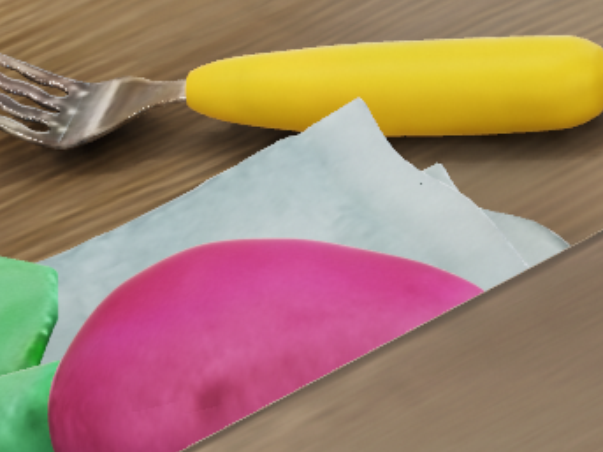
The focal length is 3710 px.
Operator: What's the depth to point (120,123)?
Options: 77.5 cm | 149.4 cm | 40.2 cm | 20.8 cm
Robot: 77.5 cm
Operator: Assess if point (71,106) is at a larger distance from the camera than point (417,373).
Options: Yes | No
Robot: Yes
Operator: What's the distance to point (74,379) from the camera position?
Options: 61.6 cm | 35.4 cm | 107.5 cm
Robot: 61.6 cm
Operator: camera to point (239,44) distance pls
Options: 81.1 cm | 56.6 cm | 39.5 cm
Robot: 81.1 cm
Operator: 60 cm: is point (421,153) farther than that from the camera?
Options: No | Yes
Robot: Yes
